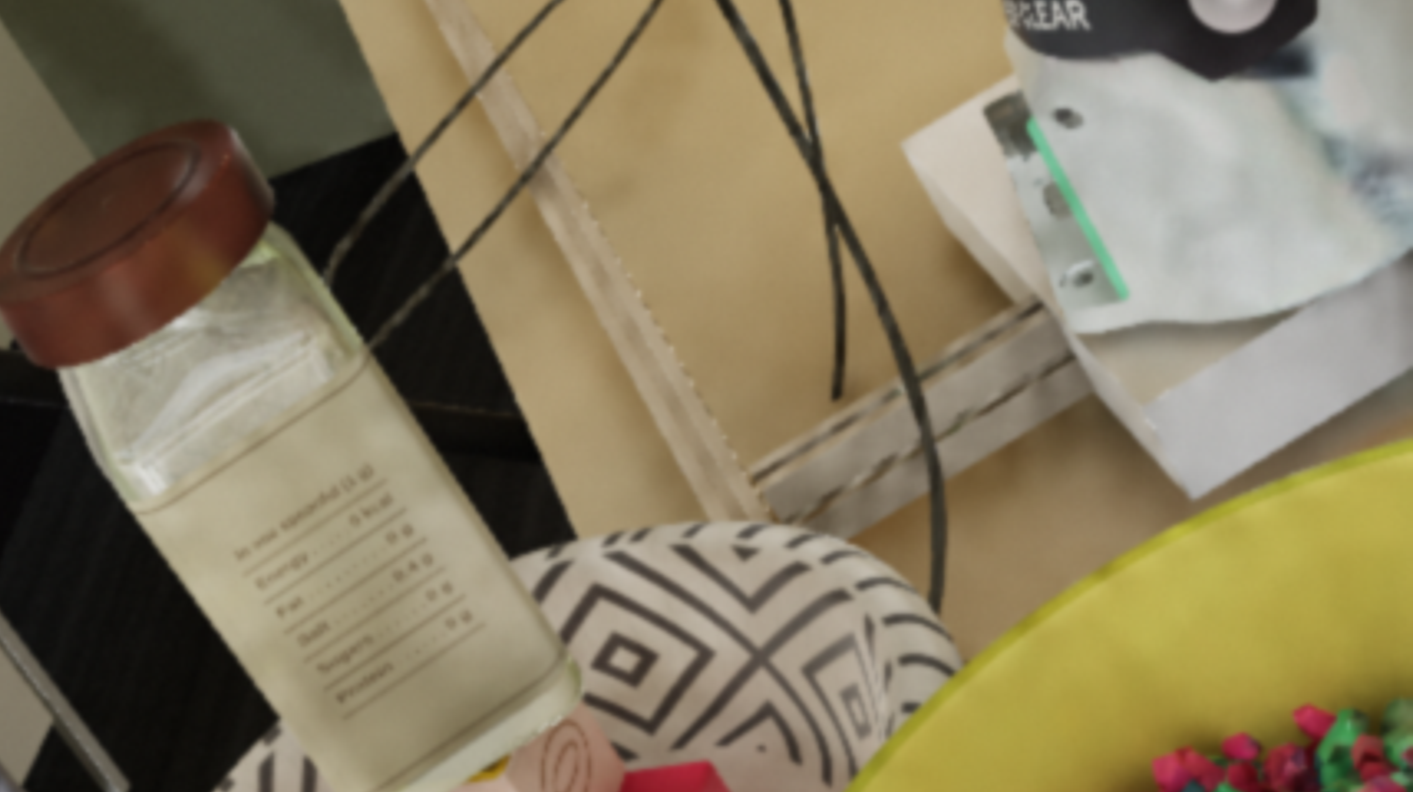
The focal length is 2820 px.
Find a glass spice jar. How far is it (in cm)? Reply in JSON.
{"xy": [331, 536], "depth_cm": 42.6}
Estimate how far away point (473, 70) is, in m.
1.54
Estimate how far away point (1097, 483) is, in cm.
102.3
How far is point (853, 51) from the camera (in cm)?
140.9
